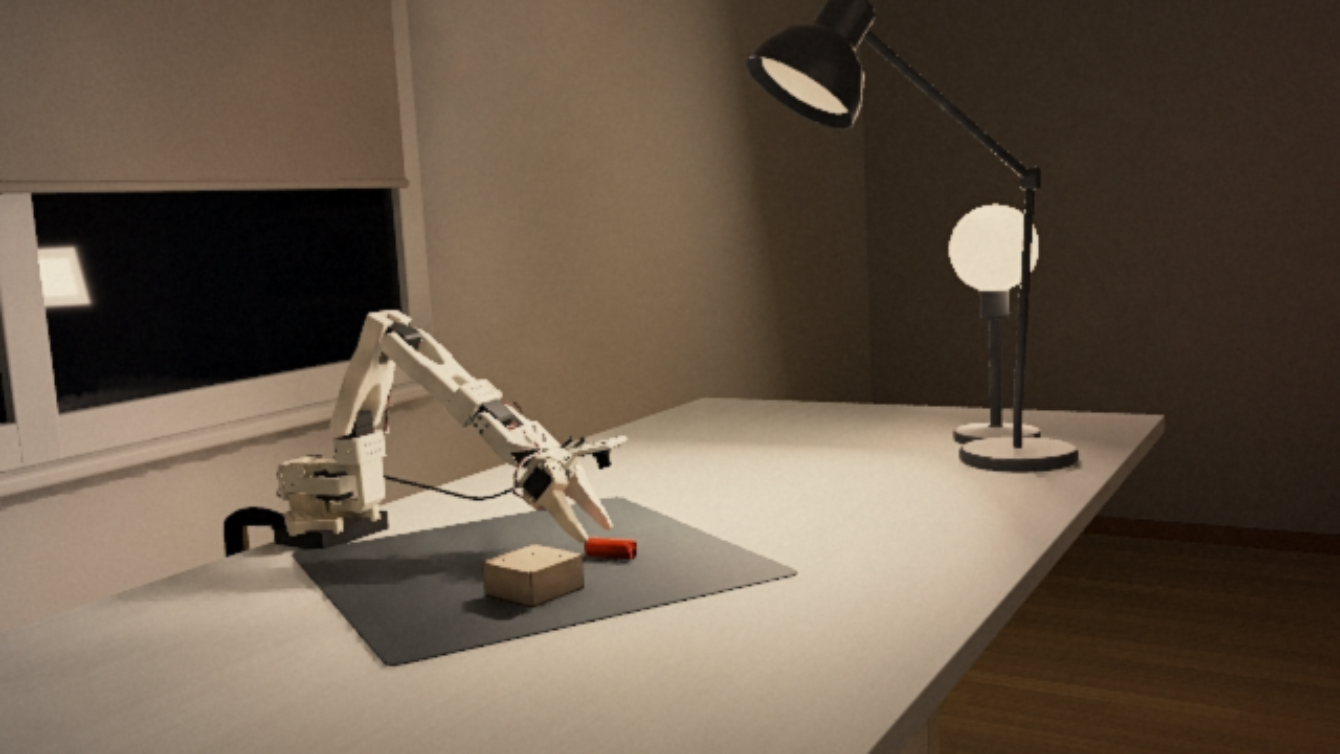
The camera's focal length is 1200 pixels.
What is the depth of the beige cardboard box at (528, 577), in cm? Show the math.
True span: about 9.4 cm
Opposite edges: (485, 592), (581, 560)
Span in pixels = sqrt((581 - 485)^2 + (592 - 560)^2) = 101 px
Depth = focal length * true span / span in pixels = 1200 * 9.4 / 101 = 111.7 cm
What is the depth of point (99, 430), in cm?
164.5
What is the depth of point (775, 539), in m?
1.256
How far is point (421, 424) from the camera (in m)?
2.246
